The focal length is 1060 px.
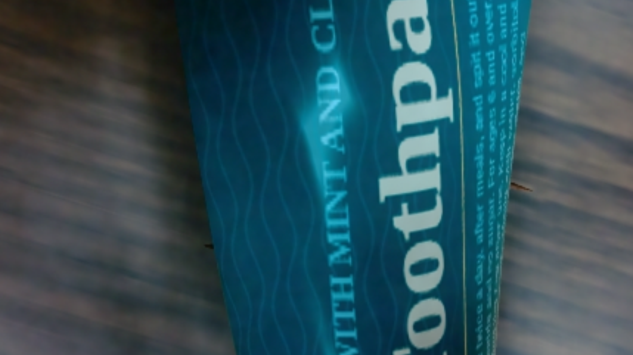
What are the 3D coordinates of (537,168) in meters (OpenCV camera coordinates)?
(0.021, -0.001, 0.101)

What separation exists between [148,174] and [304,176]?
2.5 cm

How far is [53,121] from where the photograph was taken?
0.329 ft

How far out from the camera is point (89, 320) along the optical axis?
0.354 ft

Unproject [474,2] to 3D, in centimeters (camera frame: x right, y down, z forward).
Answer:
(1.3, -1.4, 8.5)

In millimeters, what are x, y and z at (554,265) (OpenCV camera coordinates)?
(24, 9, 105)

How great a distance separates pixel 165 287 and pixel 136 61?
0.023 meters

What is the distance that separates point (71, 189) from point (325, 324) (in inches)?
1.25

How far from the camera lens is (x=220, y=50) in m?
0.080

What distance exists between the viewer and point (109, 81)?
0.324 ft

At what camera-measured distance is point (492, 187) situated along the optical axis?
0.090 m

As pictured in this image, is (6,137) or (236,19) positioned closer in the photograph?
(236,19)

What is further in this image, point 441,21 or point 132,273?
point 132,273

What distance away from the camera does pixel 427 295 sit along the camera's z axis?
8.6 centimetres

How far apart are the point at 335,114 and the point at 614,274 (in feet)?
0.131

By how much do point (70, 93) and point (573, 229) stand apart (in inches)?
1.97

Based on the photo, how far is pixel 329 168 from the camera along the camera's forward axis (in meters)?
0.082

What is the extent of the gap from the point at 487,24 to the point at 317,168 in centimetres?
1.9

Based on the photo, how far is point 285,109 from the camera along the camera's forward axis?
80mm

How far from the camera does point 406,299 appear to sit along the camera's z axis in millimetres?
86

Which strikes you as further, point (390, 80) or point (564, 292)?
point (564, 292)
